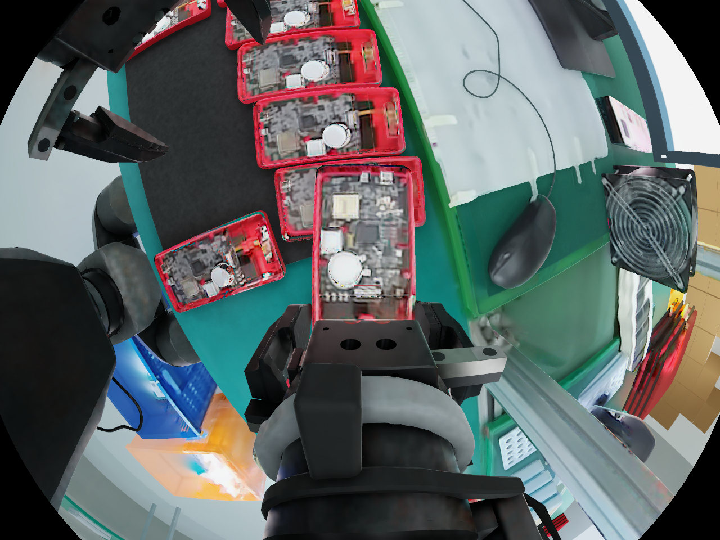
How far back from the lens is the black mouse located at <514, 246>?
Answer: Somewhere near 22.1 centimetres.
Between the white sheet located at <490, 142> and the black mouse located at <514, 246>, what's the distance?
Answer: I'd say 10.2 centimetres.
I'd like the distance from the camera to the surface at <351, 399>.
Answer: It's 3.3 centimetres away.
Give me the range from the camera to the black fan located at <654, 228>.
Answer: Around 17.7 centimetres.
How far is the surface at <177, 281> beyond the surface at <372, 261> as seen from the camera?
Answer: Depth difference is 5.4 centimetres.
Of the surface at <475, 373> and the surface at <215, 249>, which one is farther from the camera?
Answer: Probably the surface at <215, 249>.
Can you measure the surface at <475, 373> to the surface at <222, 216>?
Answer: Best guess: 23.3 centimetres.
